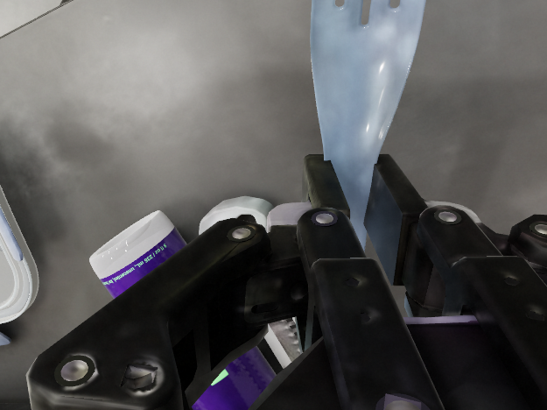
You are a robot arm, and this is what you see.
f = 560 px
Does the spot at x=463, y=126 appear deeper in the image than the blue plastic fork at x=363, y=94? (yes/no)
yes

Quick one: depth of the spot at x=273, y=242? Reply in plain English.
12.5 cm, roughly.

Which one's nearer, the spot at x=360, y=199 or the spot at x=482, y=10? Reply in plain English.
It's the spot at x=360, y=199.

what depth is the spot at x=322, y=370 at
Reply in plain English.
Looks like 8.8 cm.

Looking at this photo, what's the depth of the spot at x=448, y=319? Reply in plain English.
Maybe 10.0 cm.

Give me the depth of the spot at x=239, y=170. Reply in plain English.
Close to 28.3 cm.

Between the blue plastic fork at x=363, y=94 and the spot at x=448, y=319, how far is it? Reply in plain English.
About 7.4 cm, straight-line.

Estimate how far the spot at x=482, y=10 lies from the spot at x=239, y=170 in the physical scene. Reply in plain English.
Straight line: 12.6 cm.

